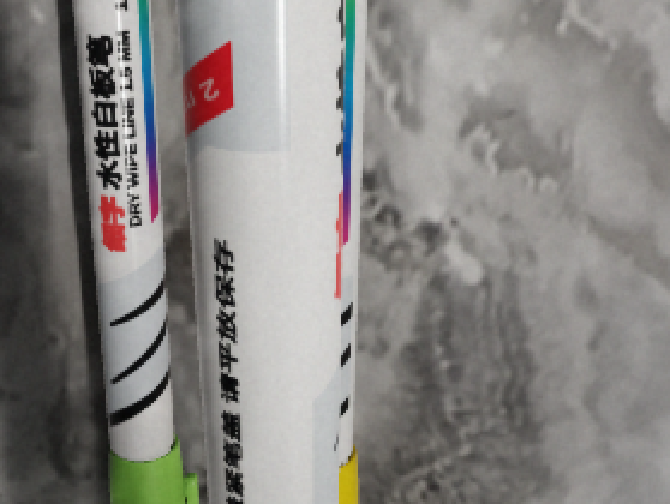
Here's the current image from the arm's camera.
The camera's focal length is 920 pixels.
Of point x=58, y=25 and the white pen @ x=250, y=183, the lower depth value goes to the white pen @ x=250, y=183.
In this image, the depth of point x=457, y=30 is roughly 12.5 cm.
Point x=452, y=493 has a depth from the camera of 15.4 cm.
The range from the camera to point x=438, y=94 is 12.8 cm.
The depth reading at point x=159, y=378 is 14.0 cm.
